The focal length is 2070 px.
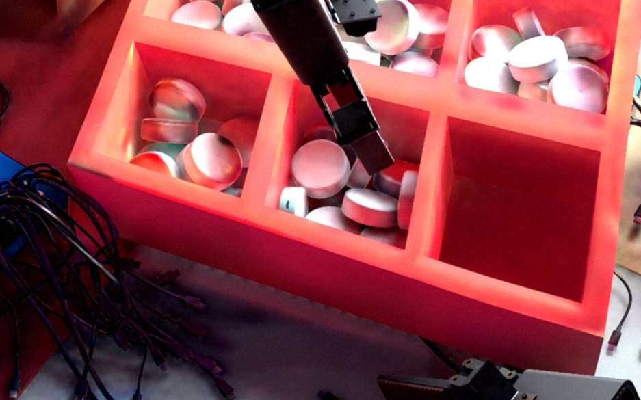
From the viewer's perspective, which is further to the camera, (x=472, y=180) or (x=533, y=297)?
(x=472, y=180)

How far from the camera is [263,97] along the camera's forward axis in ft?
5.90

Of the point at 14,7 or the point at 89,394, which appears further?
the point at 14,7

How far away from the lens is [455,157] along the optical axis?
176.2cm

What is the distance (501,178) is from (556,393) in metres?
0.28

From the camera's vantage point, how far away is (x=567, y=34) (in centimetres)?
177.7

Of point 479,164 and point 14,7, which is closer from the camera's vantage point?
point 479,164

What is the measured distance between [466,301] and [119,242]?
33.8 centimetres

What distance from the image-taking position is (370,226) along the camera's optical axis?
1734mm

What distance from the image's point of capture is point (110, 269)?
5.859ft

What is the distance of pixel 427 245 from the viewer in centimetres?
166.8

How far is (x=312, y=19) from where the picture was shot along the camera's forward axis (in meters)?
1.49

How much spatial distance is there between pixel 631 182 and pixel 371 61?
27.4cm

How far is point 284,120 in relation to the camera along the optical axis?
1732 millimetres

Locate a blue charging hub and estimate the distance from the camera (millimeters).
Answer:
[16, 222], 1696 millimeters

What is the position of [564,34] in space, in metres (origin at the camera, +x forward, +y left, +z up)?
(1.779, -0.209, 0.142)

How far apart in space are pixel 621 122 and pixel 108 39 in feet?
1.74

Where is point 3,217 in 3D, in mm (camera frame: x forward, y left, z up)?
(1732, 264, -15)

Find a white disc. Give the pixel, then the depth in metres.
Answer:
(369, 211), 1.720 metres
